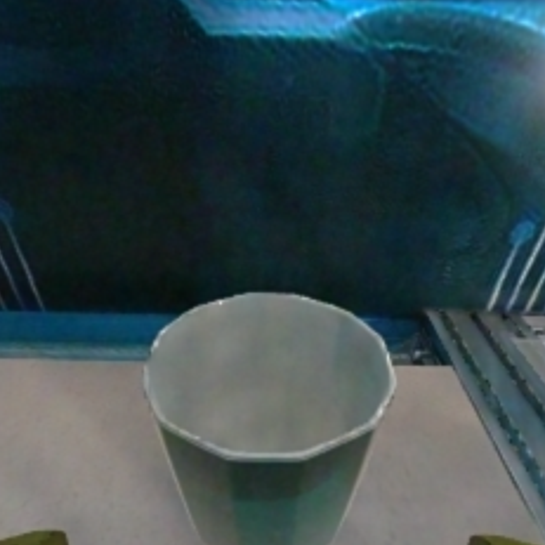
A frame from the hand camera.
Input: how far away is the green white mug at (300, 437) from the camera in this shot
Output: 0.187 m
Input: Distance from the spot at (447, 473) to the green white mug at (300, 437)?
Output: 0.095 m
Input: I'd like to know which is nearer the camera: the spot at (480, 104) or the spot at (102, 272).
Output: The spot at (480, 104)
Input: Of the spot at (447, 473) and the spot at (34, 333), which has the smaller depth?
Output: The spot at (447, 473)
